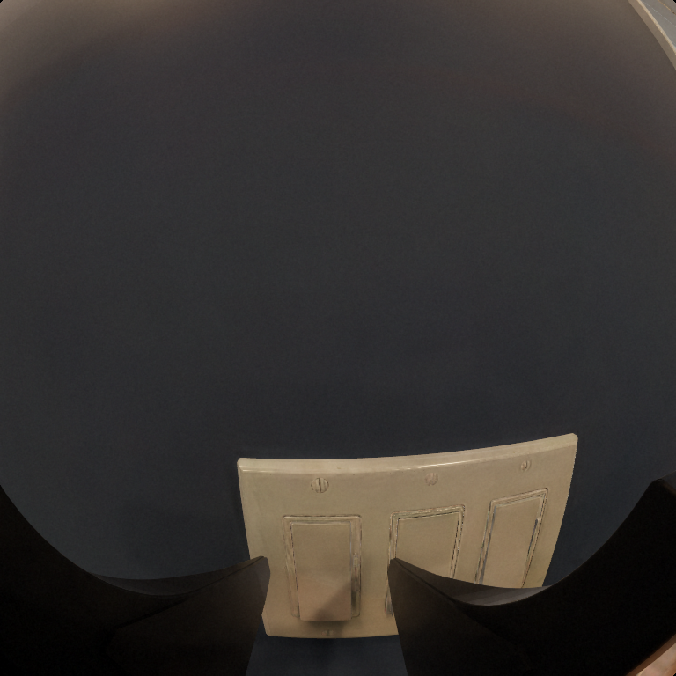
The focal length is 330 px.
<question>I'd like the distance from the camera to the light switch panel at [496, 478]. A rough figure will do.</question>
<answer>12 cm</answer>
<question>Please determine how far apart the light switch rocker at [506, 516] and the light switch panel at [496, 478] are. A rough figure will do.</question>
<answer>2 cm</answer>
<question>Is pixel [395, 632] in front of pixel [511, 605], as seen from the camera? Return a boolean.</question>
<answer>False</answer>
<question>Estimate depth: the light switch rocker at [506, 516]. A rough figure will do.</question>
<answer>12 cm</answer>
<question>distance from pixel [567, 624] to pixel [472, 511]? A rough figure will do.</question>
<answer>12 cm</answer>
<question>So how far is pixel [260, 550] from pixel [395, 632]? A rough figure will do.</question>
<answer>9 cm</answer>
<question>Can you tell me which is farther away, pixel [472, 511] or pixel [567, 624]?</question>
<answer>Pixel [472, 511]</answer>
